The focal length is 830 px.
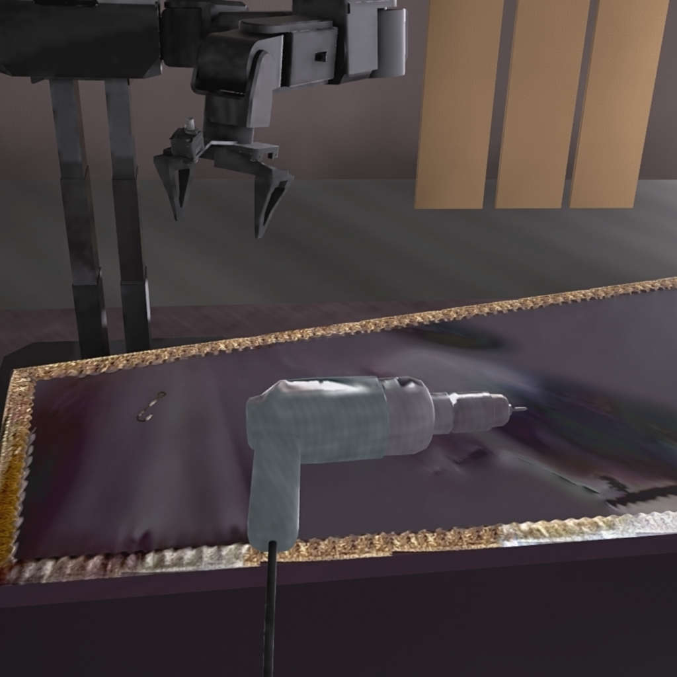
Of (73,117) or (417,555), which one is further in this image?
(73,117)

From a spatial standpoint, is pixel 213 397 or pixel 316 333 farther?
pixel 316 333

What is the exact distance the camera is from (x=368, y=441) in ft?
2.429

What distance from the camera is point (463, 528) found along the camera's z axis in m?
0.701

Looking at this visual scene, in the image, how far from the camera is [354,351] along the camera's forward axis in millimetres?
922

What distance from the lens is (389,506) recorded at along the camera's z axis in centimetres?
72.1

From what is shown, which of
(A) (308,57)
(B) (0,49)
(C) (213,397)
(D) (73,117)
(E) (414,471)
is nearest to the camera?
(E) (414,471)

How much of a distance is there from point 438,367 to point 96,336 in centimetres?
103.7

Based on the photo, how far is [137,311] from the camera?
5.649 feet

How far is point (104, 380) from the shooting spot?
84.8 cm

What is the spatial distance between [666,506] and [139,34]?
3.430 feet

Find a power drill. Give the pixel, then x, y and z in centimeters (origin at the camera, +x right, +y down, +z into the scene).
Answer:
[338, 424], at (0.0, 7.5, 72.6)

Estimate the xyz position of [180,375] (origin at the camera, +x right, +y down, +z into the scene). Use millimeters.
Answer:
(-165, 38, 864)

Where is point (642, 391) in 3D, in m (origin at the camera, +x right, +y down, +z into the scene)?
(0.327, 0.057, 0.892)

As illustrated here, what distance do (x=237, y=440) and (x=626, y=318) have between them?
52.4 cm

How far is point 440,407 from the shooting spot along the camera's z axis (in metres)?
0.763

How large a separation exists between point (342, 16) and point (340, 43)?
0.101 feet

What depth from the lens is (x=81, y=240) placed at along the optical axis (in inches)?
63.78
